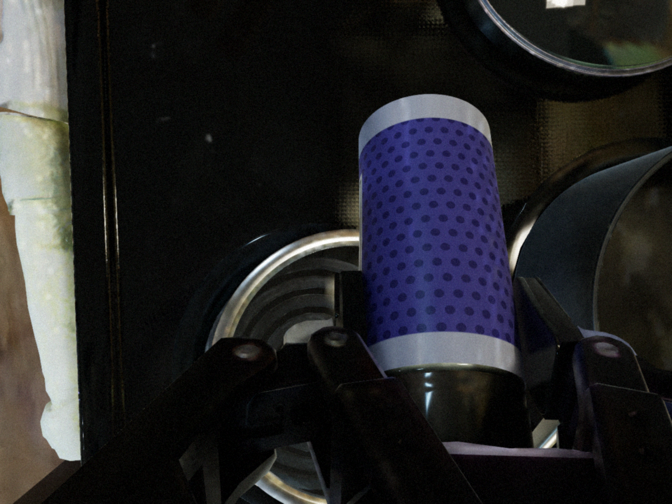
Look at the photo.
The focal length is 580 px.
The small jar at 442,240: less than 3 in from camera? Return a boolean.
false
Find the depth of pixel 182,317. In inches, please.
roughly 14.6 in
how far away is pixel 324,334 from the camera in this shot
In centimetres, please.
roughly 12.3 cm
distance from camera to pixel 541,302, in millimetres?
roughly 148 mm
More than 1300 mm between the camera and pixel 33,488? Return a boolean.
false
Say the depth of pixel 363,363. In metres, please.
roughly 0.113 m
